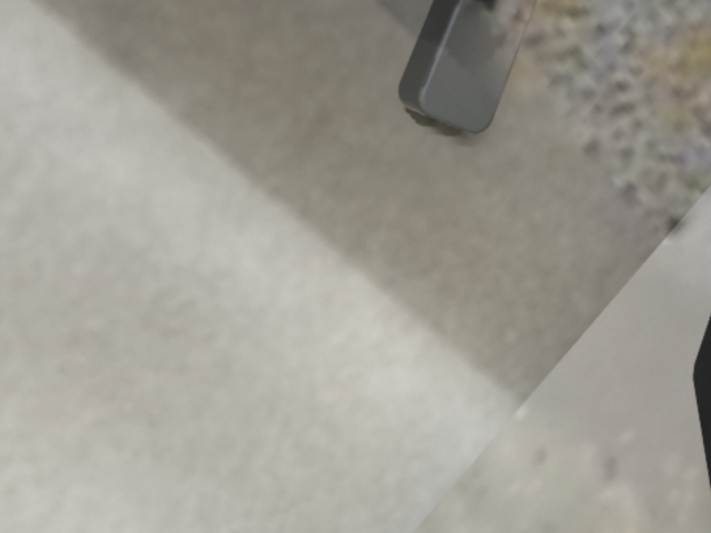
(1) Depth of the surface at (153, 312) from the viewer, in mm? Format: JSON
Solution: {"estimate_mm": 669}
(2) please estimate depth for the surface at (313, 524)
Report lengths in mm. Format: JSON
Solution: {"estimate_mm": 749}
(3) depth check: the surface at (690, 273) beyond the surface at (222, 43)? Format: JSON
Solution: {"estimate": true}
